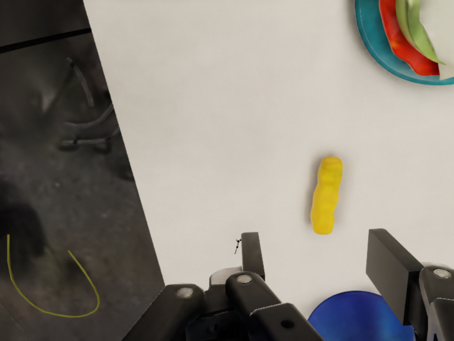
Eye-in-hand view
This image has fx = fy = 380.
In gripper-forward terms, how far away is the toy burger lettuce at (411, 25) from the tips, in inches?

0.7 inches.

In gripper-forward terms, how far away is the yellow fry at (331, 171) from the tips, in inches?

2.4 inches.

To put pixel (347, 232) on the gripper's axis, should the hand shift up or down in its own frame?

Down.

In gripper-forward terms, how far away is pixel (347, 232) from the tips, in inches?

3.6 inches.

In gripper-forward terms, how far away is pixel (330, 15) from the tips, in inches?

1.9 inches.

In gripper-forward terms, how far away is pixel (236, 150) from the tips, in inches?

2.8 inches.

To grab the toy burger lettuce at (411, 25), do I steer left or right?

Right.

